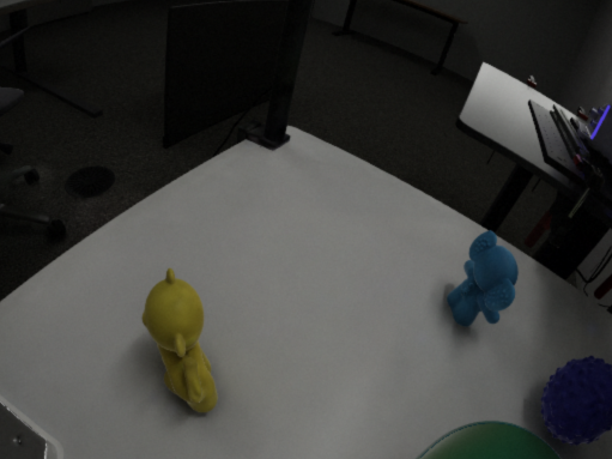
How much larger is the depth of point (53, 213) than that of point (587, 382)? Reply in plain English. Answer: Point (53, 213) is 88.7 cm farther back.
Does the purple ball at (579, 386) appear closer to the camera than point (393, 242) in this picture? Answer: yes
distance from point (291, 324) to the purple ball at (579, 386)? Reply in plain English. Answer: 26.1 cm or so.
Which of point (291, 324) and point (569, 206) is at the greater distance from the camera? Reply in plain English. Answer: Point (569, 206) is further away.
Distance of point (273, 137) from the lens? Reply in plain English. Answer: About 48.8 cm from the camera.
camera to point (507, 338) distance pls
Reply in plain English. Answer: Around 33.8 cm.
